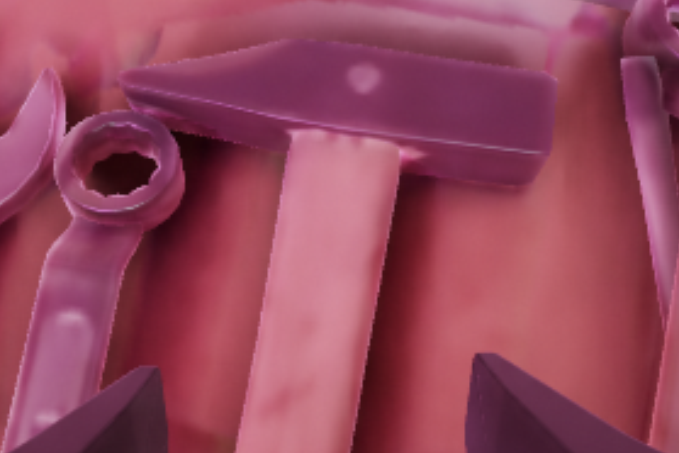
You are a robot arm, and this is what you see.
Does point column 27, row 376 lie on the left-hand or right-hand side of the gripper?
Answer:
left
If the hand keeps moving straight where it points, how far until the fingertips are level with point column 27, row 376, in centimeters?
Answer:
3.3 centimetres
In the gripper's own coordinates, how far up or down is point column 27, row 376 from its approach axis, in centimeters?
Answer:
2.0 centimetres down
